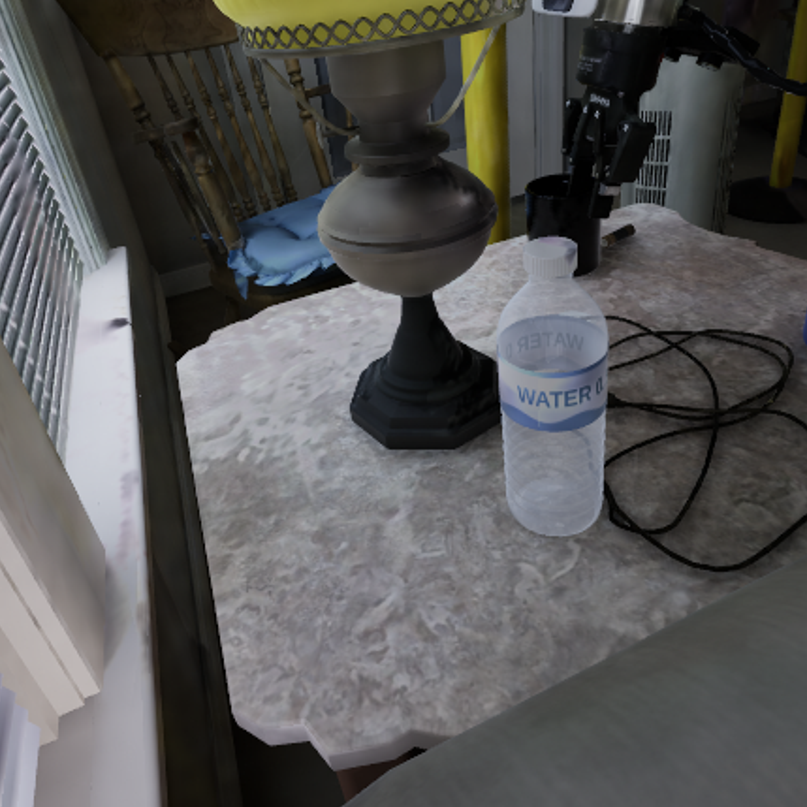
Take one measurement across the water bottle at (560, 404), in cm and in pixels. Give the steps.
True size ≈ 6.2 cm
Edge pixels: (500, 404), (607, 404)
Apparent size = 607 - 500 = 107 px
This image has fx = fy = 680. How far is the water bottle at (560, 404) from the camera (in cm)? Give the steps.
Depth = focal length * true size / apparent size = 680 * 6.2 / 107 = 39.4 cm
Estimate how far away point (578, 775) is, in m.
0.203
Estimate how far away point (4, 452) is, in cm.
39.2
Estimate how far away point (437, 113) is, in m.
2.230
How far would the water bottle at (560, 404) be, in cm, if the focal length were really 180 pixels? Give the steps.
Depth = focal length * true size / apparent size = 180 * 6.2 / 107 = 10.4 cm
